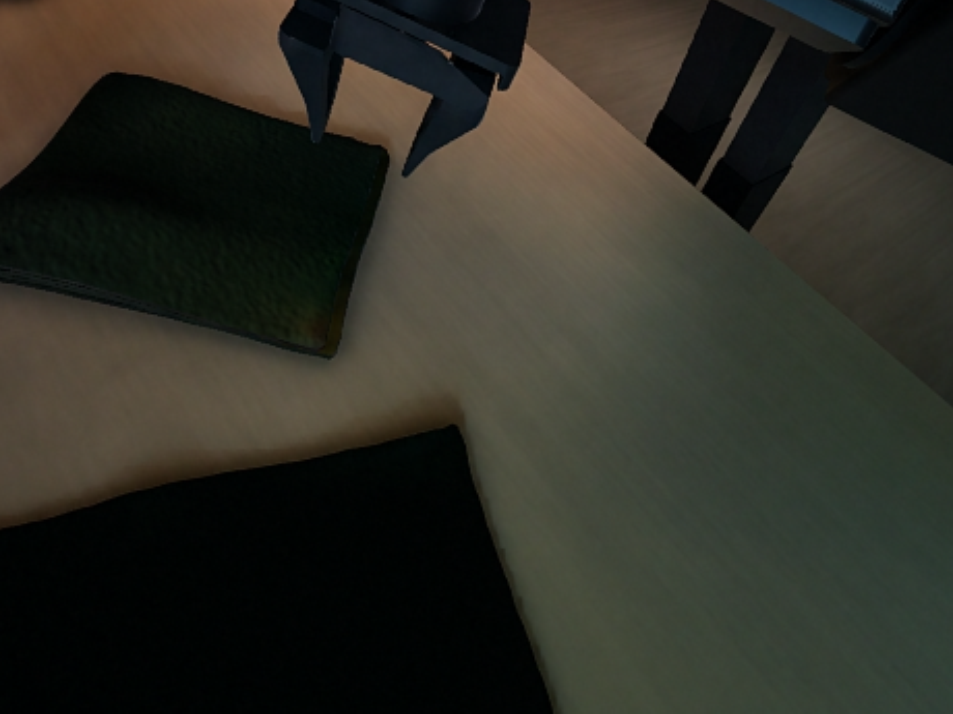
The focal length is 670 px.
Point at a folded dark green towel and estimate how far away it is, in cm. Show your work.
Pixel: (199, 174)
Opposite edges: (27, 167), (362, 251)
Apparent size = sqrt((362 - 27)^2 + (251 - 167)^2) = 345 px
Physical size ≈ 16.8 cm
Distance = focal length * physical size / apparent size = 670 * 16.8 / 345 = 32.6 cm
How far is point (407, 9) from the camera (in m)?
0.269
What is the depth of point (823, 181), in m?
1.825
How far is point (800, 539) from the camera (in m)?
0.309
